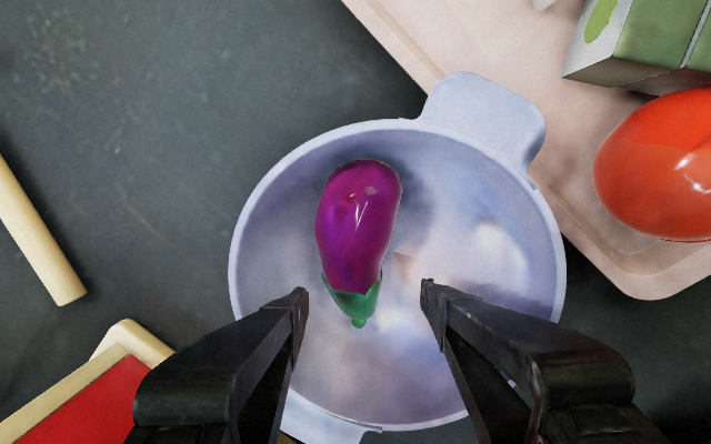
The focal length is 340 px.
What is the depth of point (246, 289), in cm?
13.4
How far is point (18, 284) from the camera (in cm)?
20.8
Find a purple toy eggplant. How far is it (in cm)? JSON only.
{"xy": [353, 269], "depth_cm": 14.1}
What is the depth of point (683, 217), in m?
0.109
